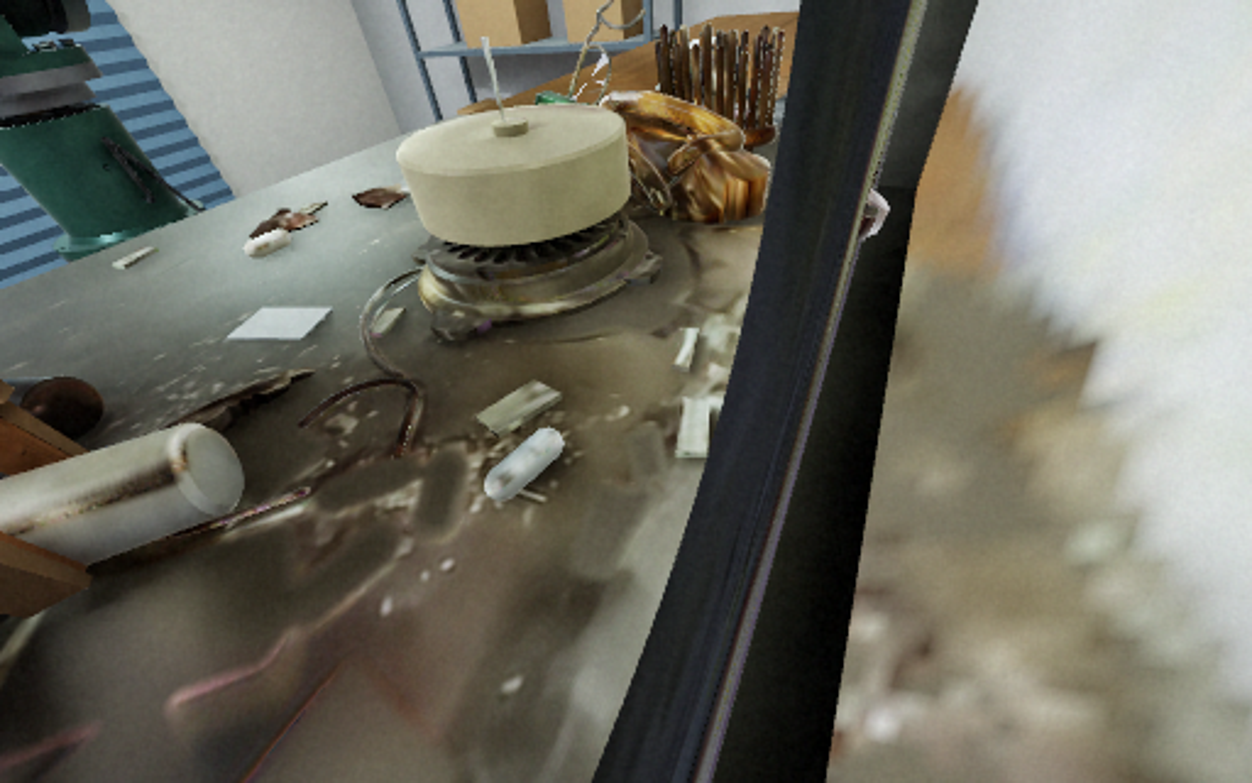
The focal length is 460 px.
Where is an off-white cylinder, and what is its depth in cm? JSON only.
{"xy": [103, 519], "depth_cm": 11.9}
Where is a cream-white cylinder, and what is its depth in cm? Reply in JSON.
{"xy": [529, 172], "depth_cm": 17.3}
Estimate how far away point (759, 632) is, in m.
0.785
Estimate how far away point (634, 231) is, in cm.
25.0
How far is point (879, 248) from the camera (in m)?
1.700
